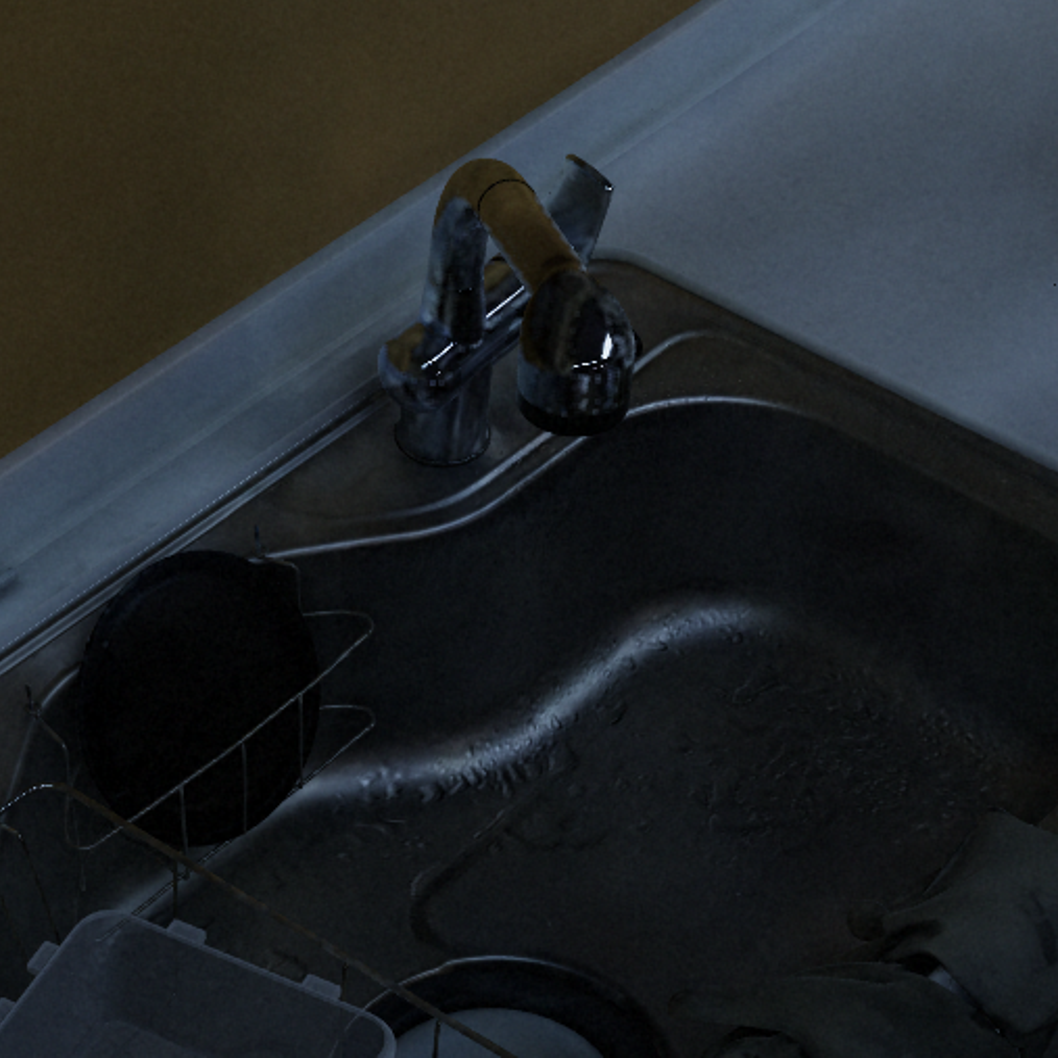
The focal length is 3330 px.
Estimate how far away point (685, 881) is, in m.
1.90
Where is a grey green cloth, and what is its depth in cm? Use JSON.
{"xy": [996, 890], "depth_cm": 160.1}
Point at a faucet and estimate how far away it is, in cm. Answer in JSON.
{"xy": [447, 391], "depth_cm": 184.7}
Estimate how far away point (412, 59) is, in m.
1.94
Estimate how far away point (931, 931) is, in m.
1.58
